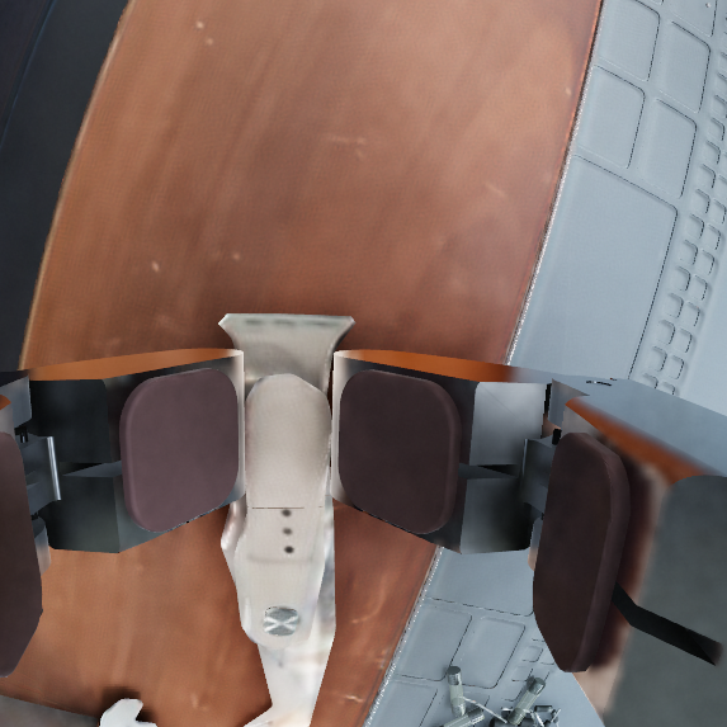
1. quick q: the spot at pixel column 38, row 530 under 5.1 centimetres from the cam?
Nope
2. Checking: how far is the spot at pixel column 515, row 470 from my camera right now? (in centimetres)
It's 10.8 centimetres away.
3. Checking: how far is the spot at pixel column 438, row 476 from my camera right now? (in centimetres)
Around 10.7 centimetres.
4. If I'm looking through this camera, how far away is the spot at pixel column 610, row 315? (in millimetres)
Depth: 173 millimetres.
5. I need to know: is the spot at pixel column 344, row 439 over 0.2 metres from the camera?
Nope
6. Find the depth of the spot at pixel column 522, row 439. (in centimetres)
Its depth is about 10.6 centimetres.
